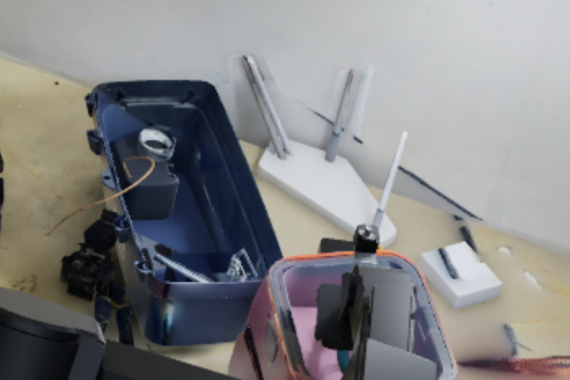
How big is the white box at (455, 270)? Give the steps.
Physical span ≈ 9.5 cm
Endpoints: (436, 249), (483, 301)
Span in pixels = √((483 - 436)² + (301 - 249)²) = 70 px
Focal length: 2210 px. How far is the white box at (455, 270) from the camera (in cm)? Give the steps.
Depth = focal length · physical span / span in pixels = 2210 · 9.5 / 70 = 299.9 cm
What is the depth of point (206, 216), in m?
2.948
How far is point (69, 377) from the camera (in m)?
2.040
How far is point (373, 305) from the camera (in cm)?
230.1
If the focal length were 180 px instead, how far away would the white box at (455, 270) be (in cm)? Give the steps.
Depth = focal length · physical span / span in pixels = 180 · 9.5 / 70 = 24.4 cm
